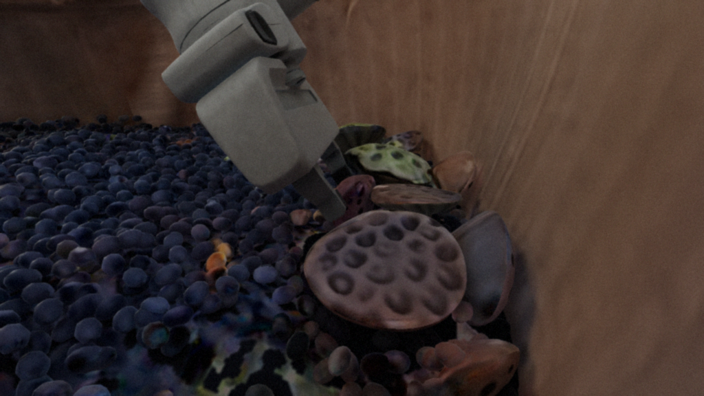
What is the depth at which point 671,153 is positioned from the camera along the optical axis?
0.318ft

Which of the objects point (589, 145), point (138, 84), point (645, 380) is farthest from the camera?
point (138, 84)

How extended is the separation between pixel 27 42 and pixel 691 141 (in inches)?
26.64

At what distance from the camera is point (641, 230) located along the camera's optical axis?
10.1cm

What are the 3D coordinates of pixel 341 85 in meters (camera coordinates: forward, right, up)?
(0.540, -0.018, 0.192)

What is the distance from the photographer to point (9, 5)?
0.41m

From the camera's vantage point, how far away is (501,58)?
30.9cm

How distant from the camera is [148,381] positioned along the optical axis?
0.15m

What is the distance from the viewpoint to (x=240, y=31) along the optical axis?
177 mm

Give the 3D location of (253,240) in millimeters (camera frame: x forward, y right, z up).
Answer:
(228, -71, -31)

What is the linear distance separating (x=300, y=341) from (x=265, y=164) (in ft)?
0.33

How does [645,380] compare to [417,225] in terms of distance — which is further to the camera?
[417,225]

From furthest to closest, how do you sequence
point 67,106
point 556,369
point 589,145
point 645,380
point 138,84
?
1. point 138,84
2. point 67,106
3. point 589,145
4. point 556,369
5. point 645,380

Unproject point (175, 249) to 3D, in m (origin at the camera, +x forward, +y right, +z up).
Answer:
(0.194, -0.108, -0.032)

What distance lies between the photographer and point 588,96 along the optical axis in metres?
0.17

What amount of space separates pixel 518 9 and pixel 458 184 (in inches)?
6.41

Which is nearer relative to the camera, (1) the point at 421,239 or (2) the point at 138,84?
(1) the point at 421,239

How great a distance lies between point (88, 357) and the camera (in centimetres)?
13.7

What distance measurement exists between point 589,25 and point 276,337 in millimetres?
243

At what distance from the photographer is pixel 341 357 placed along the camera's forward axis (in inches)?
5.98

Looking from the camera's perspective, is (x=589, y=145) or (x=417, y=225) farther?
(x=417, y=225)

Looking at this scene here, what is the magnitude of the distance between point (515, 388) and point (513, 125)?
0.620ft

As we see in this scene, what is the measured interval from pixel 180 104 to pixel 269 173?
0.49 metres
